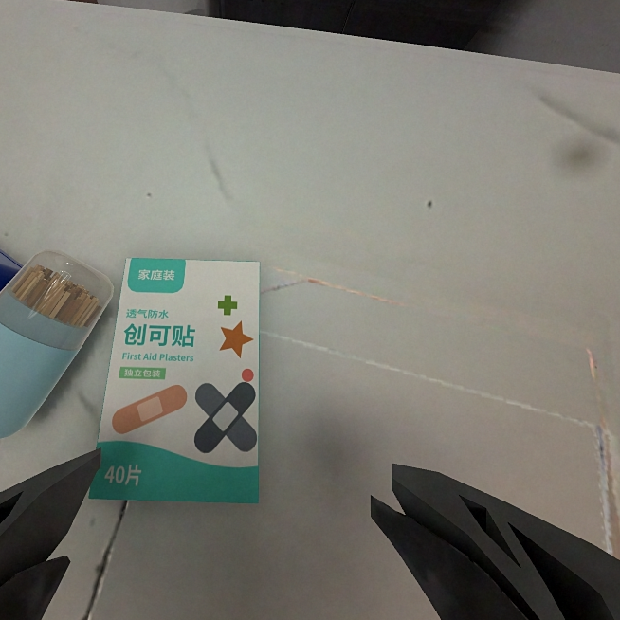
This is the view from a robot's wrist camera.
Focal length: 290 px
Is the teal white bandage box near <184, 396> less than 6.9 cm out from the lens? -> No.
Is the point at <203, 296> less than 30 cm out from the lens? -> Yes.
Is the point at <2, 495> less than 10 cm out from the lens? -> Yes.
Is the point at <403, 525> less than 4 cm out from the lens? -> No.
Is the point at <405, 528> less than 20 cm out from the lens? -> Yes.
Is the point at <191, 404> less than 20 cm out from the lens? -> Yes.
